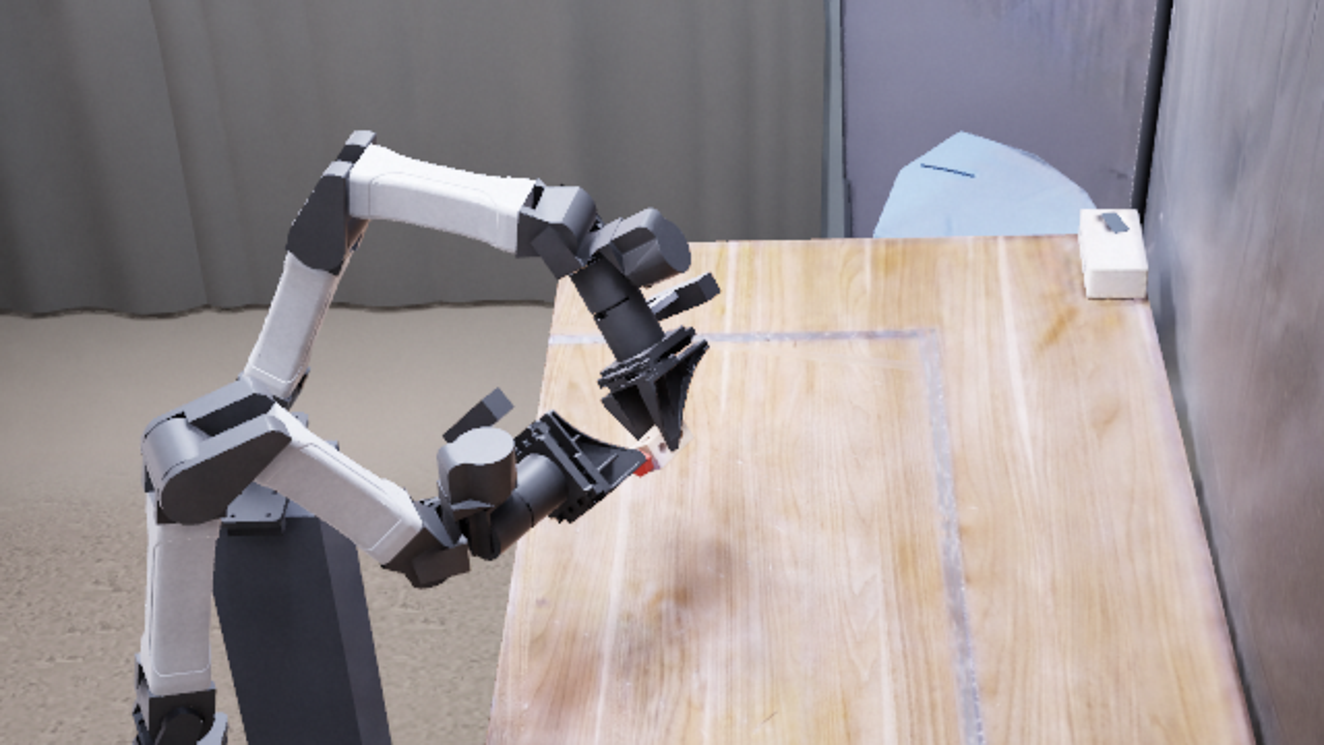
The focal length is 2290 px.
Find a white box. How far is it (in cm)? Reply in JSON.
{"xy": [1118, 239], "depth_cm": 283.1}
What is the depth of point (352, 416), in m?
4.187
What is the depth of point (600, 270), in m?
2.298
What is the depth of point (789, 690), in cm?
228.3
